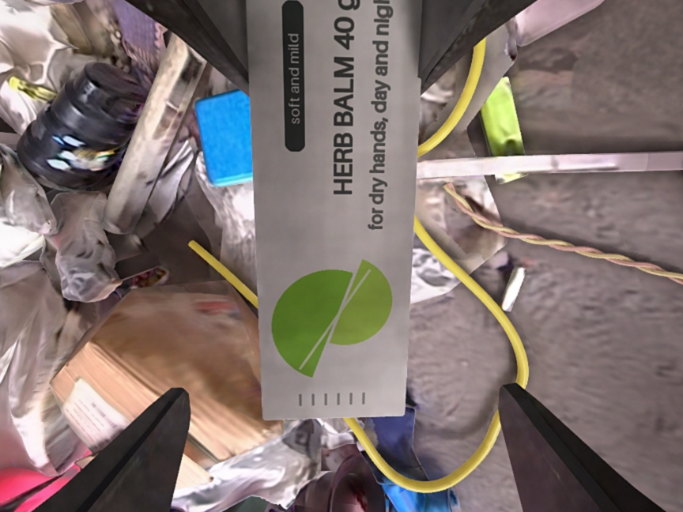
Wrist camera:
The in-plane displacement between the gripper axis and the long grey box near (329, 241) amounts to 0.6 cm left and 5.2 cm up.
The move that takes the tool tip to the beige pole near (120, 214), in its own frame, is 22.4 cm left, 3.1 cm up and 21.3 cm forward.
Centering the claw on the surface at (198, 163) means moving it 13.9 cm left and 8.1 cm up.
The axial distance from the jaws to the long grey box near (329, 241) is 0.9 cm.
